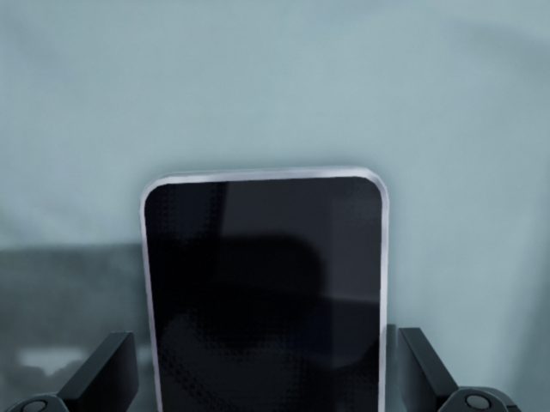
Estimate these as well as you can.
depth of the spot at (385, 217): 5.5 in.
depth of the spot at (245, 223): 5.5 in.
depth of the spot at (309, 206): 5.5 in.
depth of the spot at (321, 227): 5.5 in.
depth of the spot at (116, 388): 5.1 in.
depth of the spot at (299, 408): 6.1 in.
